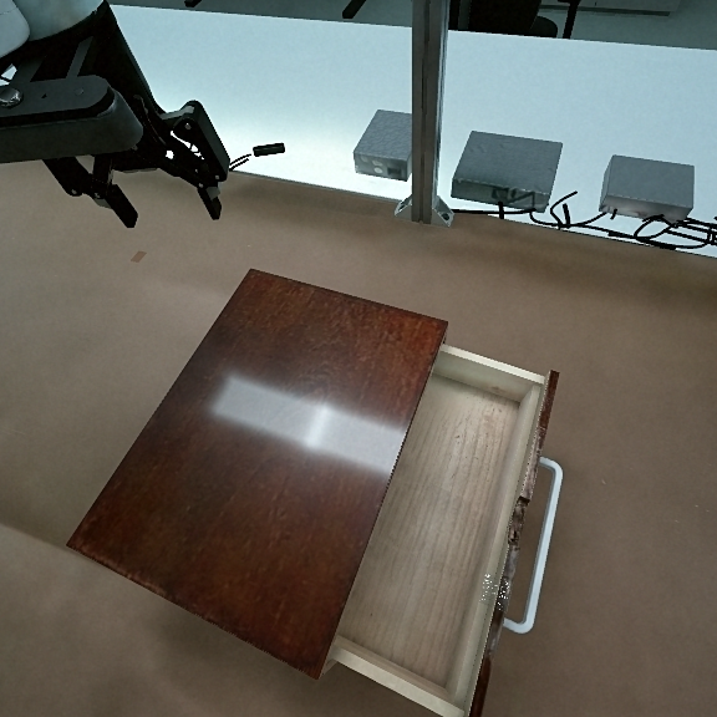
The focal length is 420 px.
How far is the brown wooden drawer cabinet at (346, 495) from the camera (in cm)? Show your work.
Real size ≈ 34.3 cm
Edge pixels: (263, 651), (441, 320)
Size in the image = √((441 − 263)² + (651 − 320)²) = 376 px
Distance from the camera = focal length × real size ÷ size in the image = 420 × 34.3 ÷ 376 = 38.3 cm
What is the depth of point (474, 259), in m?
0.772
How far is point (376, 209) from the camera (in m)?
0.859
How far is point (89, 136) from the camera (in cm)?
25.6
